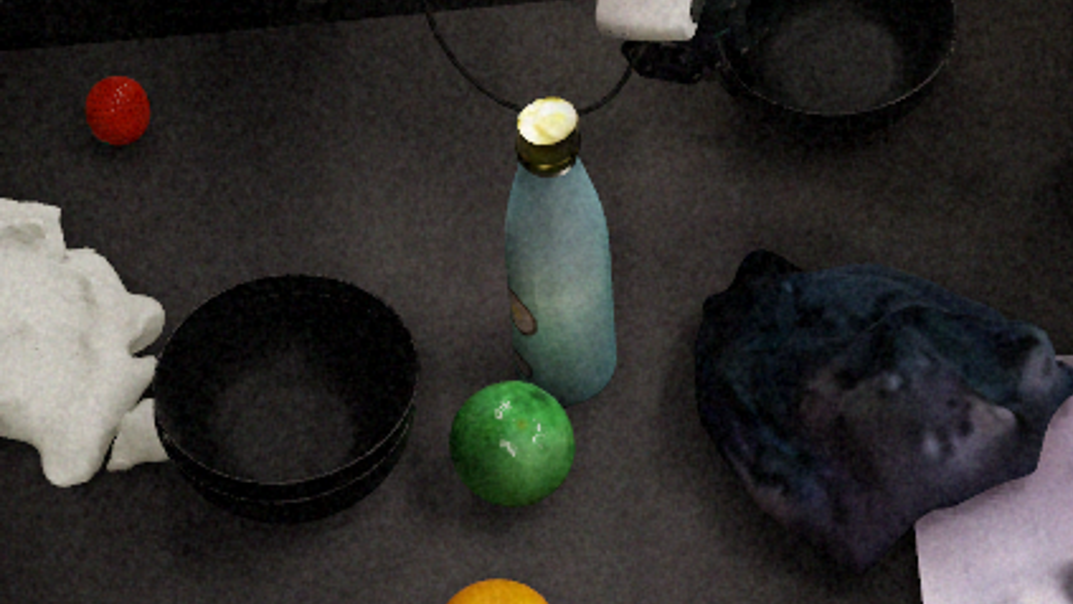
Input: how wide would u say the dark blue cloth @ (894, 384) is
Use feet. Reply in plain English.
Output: About 0.8 ft across.
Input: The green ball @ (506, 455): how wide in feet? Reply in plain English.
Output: Probably around 0.3 ft.
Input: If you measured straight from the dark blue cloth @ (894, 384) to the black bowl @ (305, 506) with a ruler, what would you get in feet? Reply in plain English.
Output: Around 1.3 ft, point to point.
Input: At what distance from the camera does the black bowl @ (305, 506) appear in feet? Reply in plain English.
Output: It's 9.2 ft away.
